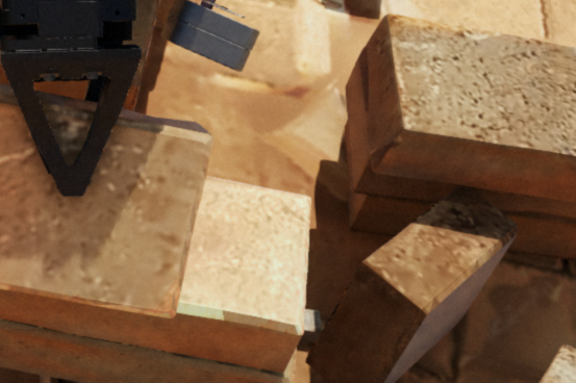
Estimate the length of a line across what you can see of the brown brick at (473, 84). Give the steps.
True size ≈ 10.8 cm
Opposite edges: (459, 185), (481, 30)
Size in the image = √((481 - 459)² + (185 - 30)²) = 157 px
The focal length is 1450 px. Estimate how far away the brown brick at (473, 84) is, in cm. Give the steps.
Depth = focal length × true size / size in the image = 1450 × 10.8 / 157 = 99.7 cm
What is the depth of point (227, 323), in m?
0.82
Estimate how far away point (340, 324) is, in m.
0.92
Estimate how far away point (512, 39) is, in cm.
98.8
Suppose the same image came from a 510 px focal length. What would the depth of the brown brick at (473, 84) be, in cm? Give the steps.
Depth = focal length × true size / size in the image = 510 × 10.8 / 157 = 35.1 cm
